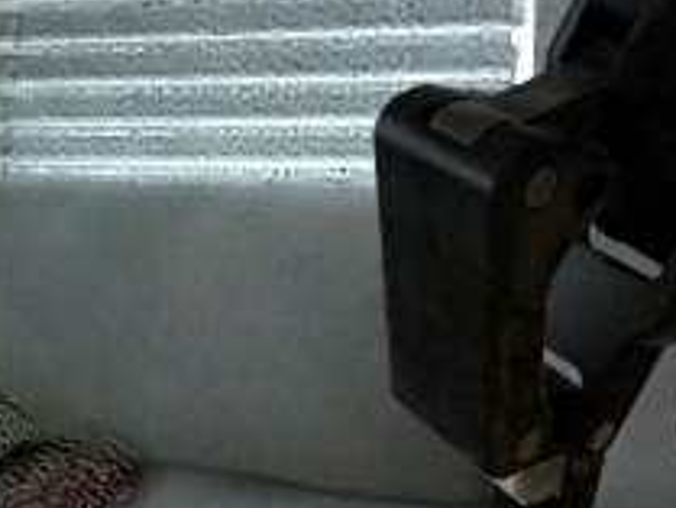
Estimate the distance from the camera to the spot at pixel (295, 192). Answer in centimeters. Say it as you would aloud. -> One hundred twenty-four centimetres.
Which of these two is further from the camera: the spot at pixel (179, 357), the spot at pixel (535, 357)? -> The spot at pixel (179, 357).
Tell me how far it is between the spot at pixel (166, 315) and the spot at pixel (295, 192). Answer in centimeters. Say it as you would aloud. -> Twenty-two centimetres.
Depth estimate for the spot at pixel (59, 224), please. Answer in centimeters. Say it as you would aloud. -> One hundred thirty centimetres.
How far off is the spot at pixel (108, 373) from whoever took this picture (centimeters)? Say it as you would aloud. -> One hundred twenty-nine centimetres.
